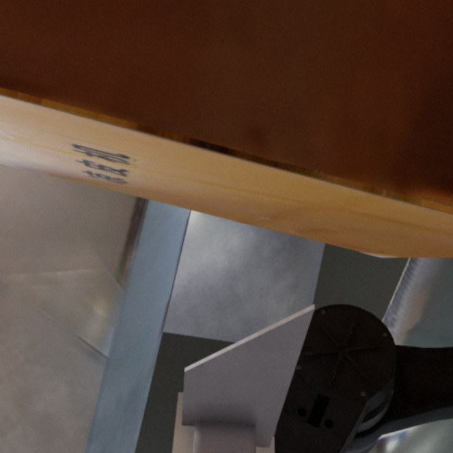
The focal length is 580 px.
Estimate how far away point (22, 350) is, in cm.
121.7
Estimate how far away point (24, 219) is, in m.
1.253
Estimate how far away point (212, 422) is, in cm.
8.5
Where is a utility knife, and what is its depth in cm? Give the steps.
Location: (228, 414)
Endpoints: (183, 380), (284, 403)
Span in the image = sqrt((284 - 183)**2 + (403 - 380)**2) = 104 px
Actual span ~ 1.5 cm
Distance from the camera = focal length * actual span / span in the image = 580 * 1.5 / 104 = 8.4 cm
